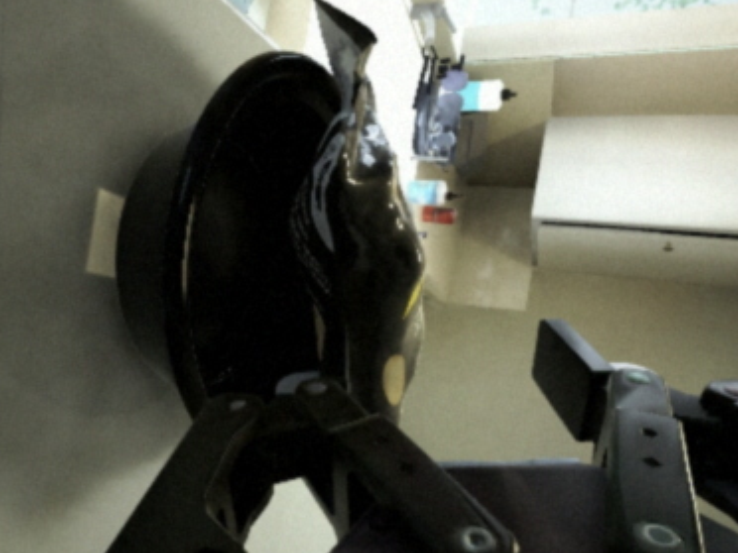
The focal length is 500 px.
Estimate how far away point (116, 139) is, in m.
0.19
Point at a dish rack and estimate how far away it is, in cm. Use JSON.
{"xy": [441, 135], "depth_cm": 147.3}
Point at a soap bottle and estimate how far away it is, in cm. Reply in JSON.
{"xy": [435, 193], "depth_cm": 150.0}
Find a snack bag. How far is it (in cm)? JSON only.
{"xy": [381, 276], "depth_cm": 16.3}
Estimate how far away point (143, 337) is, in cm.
20.1
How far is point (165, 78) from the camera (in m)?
0.21
